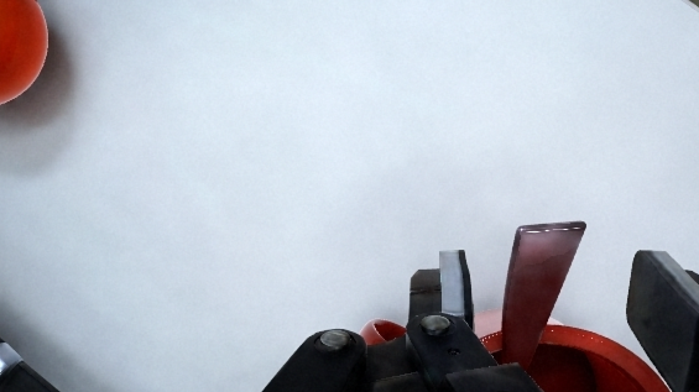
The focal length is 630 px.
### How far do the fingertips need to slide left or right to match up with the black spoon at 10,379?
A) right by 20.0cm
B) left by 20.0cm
B) left by 20.0cm

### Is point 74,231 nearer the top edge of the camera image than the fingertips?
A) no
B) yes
B) yes

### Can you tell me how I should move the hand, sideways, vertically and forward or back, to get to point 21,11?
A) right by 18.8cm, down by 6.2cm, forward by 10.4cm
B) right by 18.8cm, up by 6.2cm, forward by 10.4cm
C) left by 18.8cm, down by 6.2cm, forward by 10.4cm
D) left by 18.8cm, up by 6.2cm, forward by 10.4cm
D) left by 18.8cm, up by 6.2cm, forward by 10.4cm

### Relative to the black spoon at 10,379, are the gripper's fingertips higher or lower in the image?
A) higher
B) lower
A) higher

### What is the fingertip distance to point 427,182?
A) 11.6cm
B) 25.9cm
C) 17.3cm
A) 11.6cm

